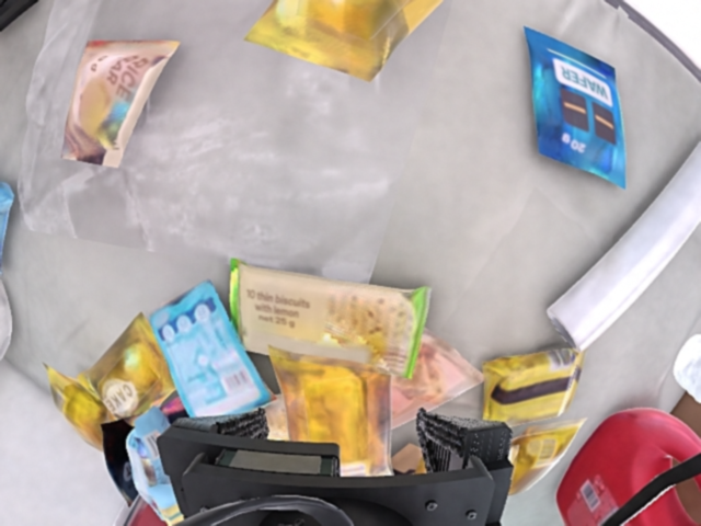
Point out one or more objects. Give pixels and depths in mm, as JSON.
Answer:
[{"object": "yellow cake packet", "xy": [135, 363], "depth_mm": 205}, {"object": "rice bar packet", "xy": [111, 114], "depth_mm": 148}, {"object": "light blue flat sachet", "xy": [204, 362], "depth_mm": 207}, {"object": "blue packet", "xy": [560, 92], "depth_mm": 155}, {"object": "white roll", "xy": [670, 224], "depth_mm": 155}]

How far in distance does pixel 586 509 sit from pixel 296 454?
0.337 metres

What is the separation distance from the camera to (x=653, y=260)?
0.159 meters

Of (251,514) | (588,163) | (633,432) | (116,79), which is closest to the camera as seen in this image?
(251,514)

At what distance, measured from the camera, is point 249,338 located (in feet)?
0.656

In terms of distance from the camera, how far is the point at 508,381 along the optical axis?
0.209 metres

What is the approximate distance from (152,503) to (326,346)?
197 millimetres

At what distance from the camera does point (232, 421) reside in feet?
0.427

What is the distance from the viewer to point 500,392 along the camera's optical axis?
0.709 feet

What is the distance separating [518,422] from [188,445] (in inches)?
9.30

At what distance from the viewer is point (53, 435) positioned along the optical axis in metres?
0.216

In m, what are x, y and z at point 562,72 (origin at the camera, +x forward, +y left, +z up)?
(0.151, -0.127, 0.114)

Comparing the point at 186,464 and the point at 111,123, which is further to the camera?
the point at 111,123

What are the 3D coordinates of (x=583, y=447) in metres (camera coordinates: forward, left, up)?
(0.260, -0.249, -0.197)

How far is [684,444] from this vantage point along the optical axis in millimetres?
154

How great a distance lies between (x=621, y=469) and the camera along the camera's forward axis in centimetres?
20.0

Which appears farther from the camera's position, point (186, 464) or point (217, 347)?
point (217, 347)
